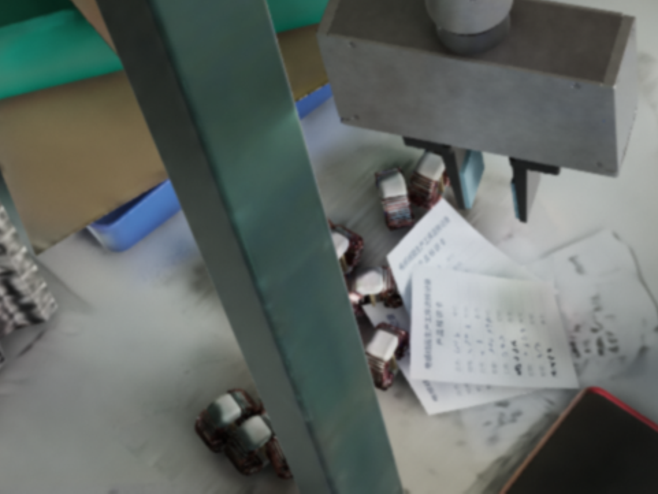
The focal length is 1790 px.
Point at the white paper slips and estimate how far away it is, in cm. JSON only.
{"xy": [479, 308], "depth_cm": 102.5}
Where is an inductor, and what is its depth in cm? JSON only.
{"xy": [397, 204], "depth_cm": 105.2}
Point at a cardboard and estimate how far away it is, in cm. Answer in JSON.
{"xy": [89, 163], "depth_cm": 107.9}
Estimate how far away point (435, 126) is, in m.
0.930
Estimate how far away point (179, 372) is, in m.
1.046
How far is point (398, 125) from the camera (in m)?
0.941
